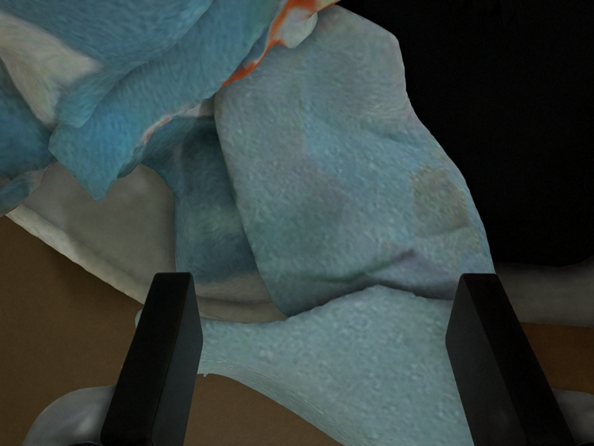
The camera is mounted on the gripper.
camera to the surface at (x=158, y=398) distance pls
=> 76 mm.
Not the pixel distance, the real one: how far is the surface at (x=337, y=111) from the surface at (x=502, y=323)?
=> 103 mm.
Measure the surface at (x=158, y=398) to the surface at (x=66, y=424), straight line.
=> 14 mm.
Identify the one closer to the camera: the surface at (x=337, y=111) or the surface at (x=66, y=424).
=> The surface at (x=66, y=424).
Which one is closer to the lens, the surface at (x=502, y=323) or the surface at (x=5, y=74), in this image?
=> The surface at (x=502, y=323).
